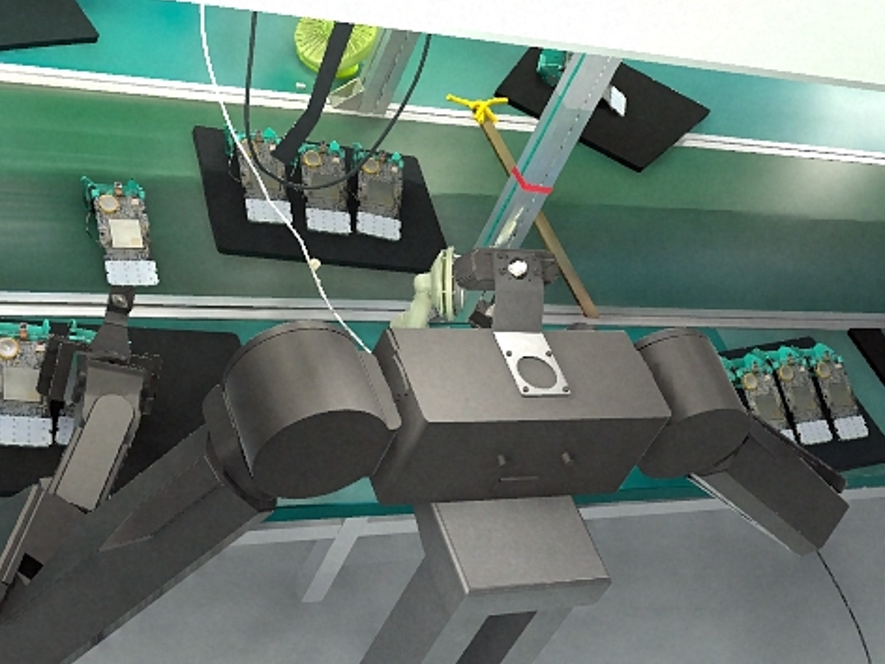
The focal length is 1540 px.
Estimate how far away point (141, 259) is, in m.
1.995
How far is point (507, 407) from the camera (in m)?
1.344
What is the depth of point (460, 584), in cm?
134.6
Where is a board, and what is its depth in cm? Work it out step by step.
Location: (130, 207)
Opposite edges: (99, 234), (149, 226)
Apparent size = √((149 − 99)² + (234 − 226)²) = 51 px
Physical size ≈ 6.7 cm
Depth = focal length × physical size / apparent size = 1540 × 6.7 / 51 = 202.3 cm
